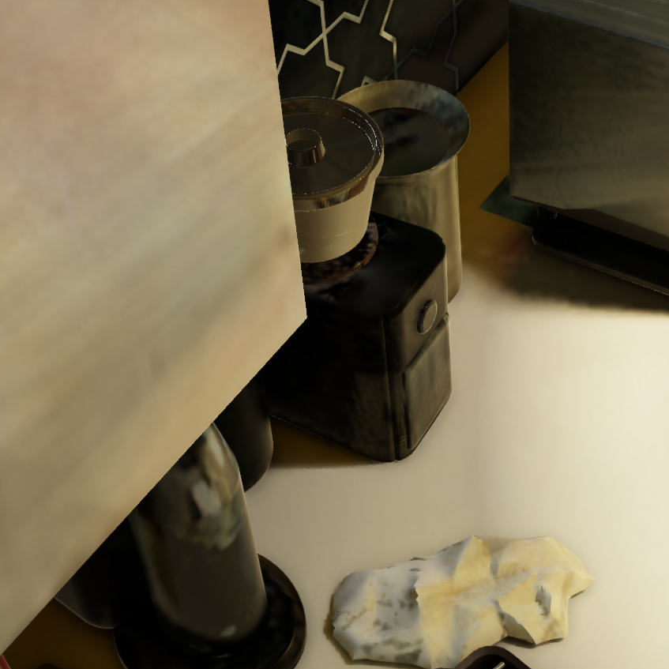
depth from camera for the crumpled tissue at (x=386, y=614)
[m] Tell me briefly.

Somewhere near 1.36 metres.

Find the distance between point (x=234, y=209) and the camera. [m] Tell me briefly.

0.89 metres, roughly.

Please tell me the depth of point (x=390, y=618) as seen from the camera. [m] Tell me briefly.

Estimated at 1.35 metres.

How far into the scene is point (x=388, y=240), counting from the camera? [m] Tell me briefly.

I'd estimate 1.42 metres.

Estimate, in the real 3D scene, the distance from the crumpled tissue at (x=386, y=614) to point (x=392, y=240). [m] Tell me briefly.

Approximately 0.30 metres.

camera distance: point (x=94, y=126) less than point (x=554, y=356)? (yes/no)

Yes.

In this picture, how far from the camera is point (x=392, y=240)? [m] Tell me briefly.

I'd estimate 1.42 metres.

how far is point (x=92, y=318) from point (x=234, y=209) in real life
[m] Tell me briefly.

Around 0.11 metres, point to point.

